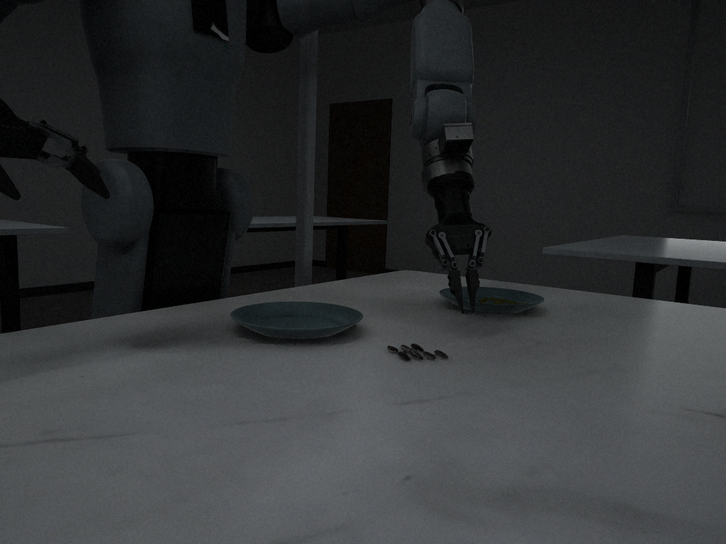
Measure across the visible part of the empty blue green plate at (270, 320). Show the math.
True size ≈ 17.0 cm
Edges: (234, 320), (360, 320)
Size in the image = 360 − 234 = 126 px
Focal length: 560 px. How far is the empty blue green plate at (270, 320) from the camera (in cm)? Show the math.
Depth = focal length × true size ÷ size in the image = 560 × 17.0 ÷ 126 = 75.6 cm
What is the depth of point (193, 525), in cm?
31.9
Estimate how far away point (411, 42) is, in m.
0.953
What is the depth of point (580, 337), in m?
0.807
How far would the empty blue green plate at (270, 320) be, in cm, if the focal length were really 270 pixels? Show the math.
Depth = focal length × true size ÷ size in the image = 270 × 17.0 ÷ 126 = 36.4 cm
